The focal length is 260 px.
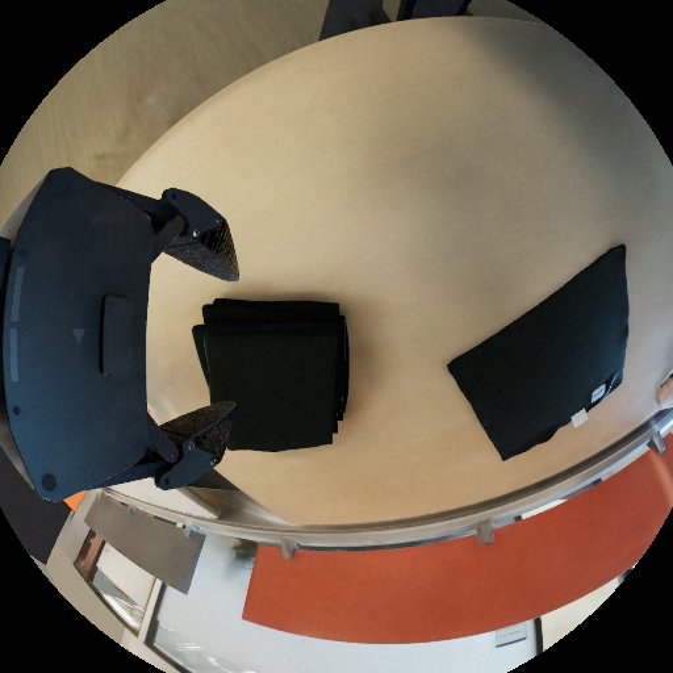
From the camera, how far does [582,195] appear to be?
0.160 meters

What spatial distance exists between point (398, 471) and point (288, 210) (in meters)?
0.452

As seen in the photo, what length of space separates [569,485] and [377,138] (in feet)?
2.881

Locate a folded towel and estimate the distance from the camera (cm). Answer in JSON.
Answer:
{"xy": [281, 402], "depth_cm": 27.0}

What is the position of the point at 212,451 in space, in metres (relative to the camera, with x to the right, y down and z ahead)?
(-0.070, 0.065, 0.126)

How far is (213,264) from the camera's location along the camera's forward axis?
14.2 cm

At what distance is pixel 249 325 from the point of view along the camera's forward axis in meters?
0.242

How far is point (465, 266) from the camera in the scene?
0.745ft

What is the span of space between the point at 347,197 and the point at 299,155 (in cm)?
5.9

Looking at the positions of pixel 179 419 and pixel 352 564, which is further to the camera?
pixel 352 564

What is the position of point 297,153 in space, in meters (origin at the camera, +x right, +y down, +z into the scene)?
(-0.034, -0.160, 0.186)

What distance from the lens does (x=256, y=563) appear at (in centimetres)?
61.7

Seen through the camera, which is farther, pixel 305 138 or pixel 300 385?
pixel 300 385

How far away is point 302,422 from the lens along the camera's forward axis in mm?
285

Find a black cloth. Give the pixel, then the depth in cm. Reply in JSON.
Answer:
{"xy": [556, 352], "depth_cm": 26.3}

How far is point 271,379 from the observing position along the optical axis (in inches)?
10.06

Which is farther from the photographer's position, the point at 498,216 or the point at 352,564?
the point at 352,564

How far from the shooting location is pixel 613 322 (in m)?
0.225

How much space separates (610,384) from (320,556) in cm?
86.9
